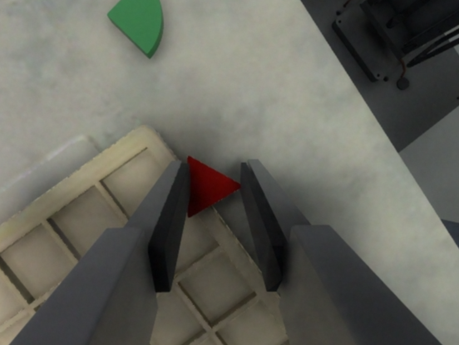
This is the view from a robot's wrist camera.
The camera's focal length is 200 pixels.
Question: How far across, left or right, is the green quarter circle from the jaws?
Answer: 30 mm to the left.

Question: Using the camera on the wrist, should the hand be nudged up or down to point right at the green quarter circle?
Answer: Up.

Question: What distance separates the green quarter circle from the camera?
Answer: 91 mm.

